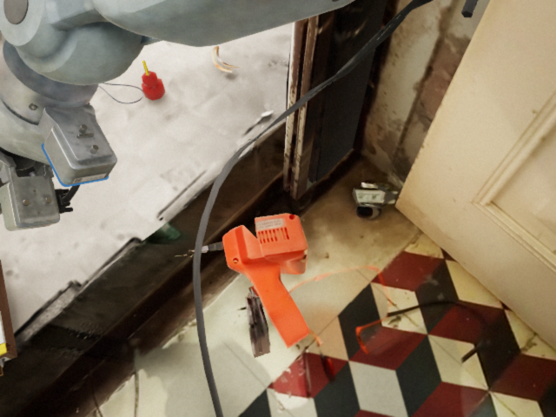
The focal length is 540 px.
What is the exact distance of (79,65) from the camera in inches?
14.93

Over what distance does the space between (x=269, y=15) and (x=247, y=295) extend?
496mm

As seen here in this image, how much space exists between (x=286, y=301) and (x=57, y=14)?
0.46 m

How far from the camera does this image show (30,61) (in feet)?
1.28

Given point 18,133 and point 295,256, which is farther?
point 295,256

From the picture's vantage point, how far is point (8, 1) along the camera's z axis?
364 millimetres

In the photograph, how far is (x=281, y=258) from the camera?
716 millimetres

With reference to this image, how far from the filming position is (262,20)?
0.33 meters

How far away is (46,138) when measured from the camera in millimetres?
430

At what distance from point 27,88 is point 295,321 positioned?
1.404ft

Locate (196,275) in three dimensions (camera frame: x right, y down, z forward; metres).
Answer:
(-0.047, 0.039, 0.310)

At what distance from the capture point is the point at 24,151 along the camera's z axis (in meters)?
0.46

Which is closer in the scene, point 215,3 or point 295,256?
point 215,3

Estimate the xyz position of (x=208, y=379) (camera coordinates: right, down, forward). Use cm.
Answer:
(-3.8, 9.3, 29.5)

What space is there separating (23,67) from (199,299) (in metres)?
0.24

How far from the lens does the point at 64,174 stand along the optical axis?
41.7 cm

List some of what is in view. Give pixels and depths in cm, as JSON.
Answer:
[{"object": "red two-lobed ornament", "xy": [148, 83], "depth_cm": 73.2}]

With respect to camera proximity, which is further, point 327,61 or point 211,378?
point 327,61
